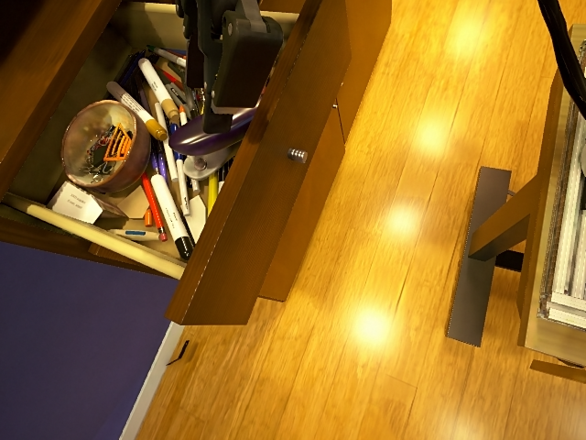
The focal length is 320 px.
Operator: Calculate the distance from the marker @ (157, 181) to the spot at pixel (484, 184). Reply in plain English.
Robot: A straight line from the marker @ (157, 181) to the spot at pixel (484, 184) would be 1.140m long.
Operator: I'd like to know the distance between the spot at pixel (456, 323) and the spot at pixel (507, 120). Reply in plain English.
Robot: distance from the spot at pixel (456, 323) to the spot at pixel (507, 120) is roughly 0.855m
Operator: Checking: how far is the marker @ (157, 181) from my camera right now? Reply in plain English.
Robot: The distance between the camera and the marker @ (157, 181) comes out to 0.379m.
